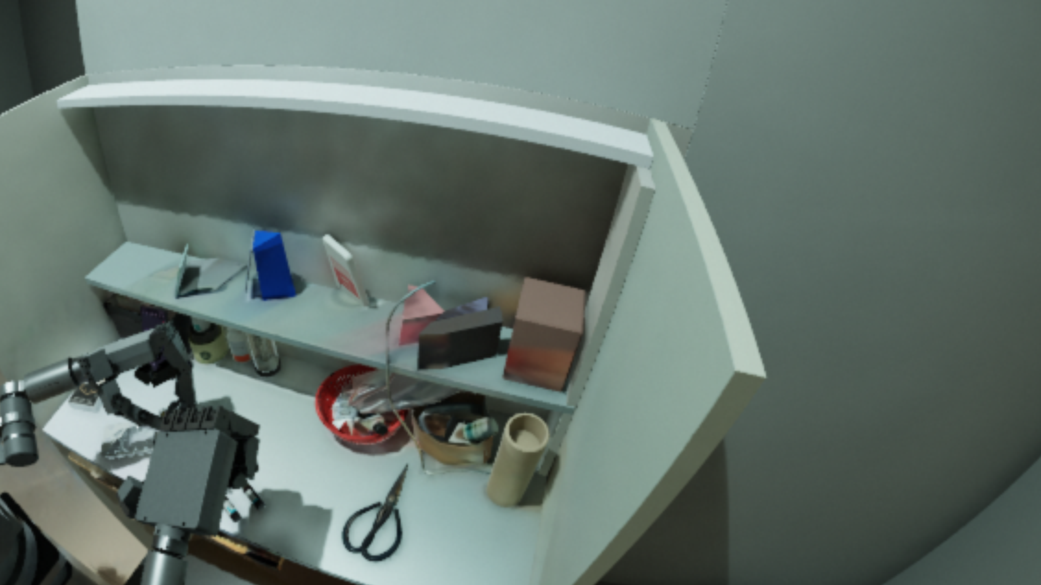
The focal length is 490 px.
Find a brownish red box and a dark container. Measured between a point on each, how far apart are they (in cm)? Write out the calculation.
Brownish red box: pixel (528, 351), depth ≈ 69.0 cm
Dark container: pixel (440, 342), depth ≈ 70.7 cm
Difference across the image ≈ 12.7 cm
Depth difference = 70.7 - 69.0 = 1.7 cm
Straight-line distance = √(difference across the image² + depth difference²) = √(12.7² + 1.7²) = 12.8 cm
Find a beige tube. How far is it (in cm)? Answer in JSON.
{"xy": [523, 451], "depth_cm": 65.9}
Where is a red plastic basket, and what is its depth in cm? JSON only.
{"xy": [323, 408], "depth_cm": 87.2}
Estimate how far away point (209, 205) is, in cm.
81.9
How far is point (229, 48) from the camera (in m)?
0.62
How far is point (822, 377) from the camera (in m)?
0.73
